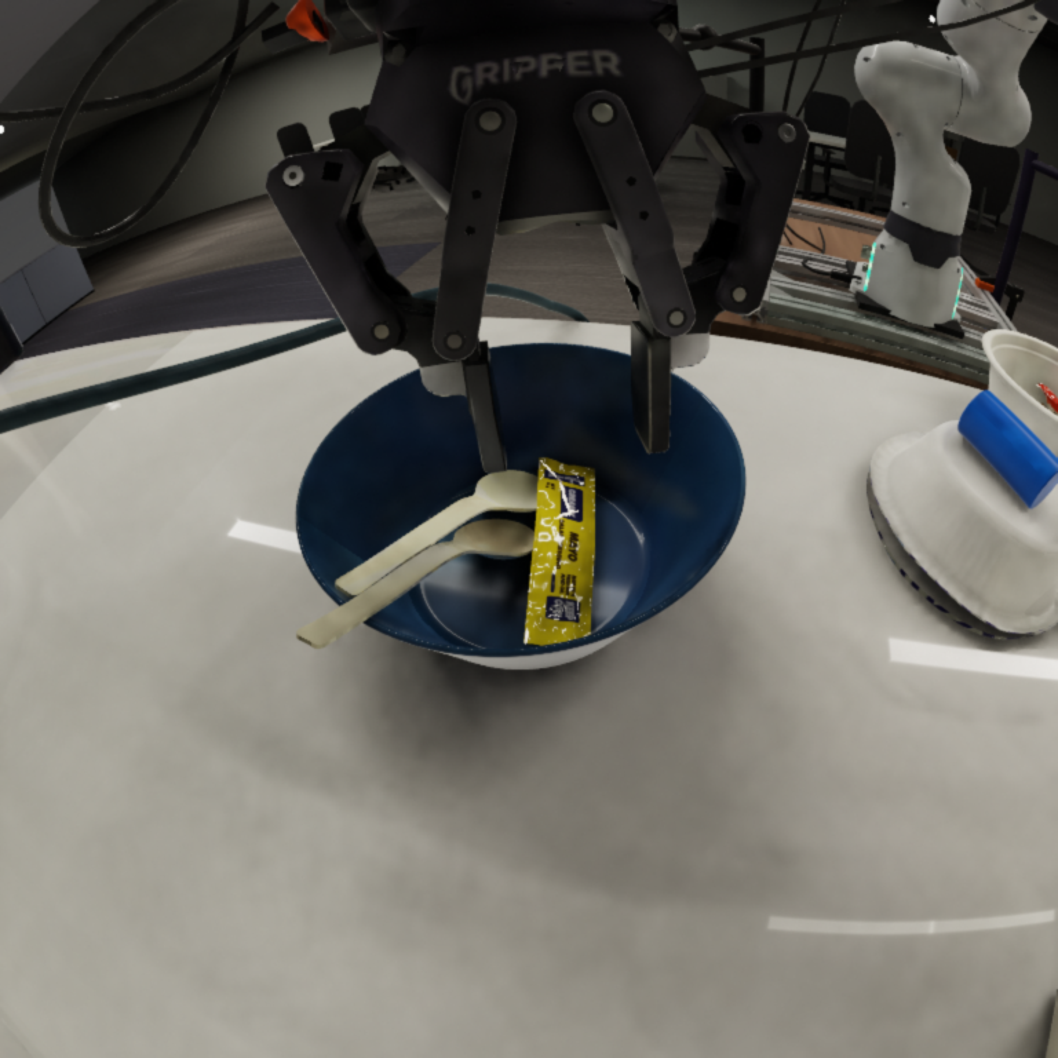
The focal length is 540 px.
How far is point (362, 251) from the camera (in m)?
0.124
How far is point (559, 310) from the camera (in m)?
0.402
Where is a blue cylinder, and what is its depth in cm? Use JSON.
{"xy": [1031, 458], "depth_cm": 17.8}
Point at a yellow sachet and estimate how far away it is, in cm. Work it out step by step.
Position in the image: (564, 496)
Opposite edges: (533, 550), (595, 556)
Apparent span = √((595 − 533)² + (556 − 550)²) = 62 px
True span ≈ 2.8 cm
Depth = focal length × true span / apparent span = 540 × 2.8 / 62 = 24.4 cm
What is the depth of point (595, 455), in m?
0.274
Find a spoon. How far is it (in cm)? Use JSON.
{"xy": [509, 546], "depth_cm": 25.4}
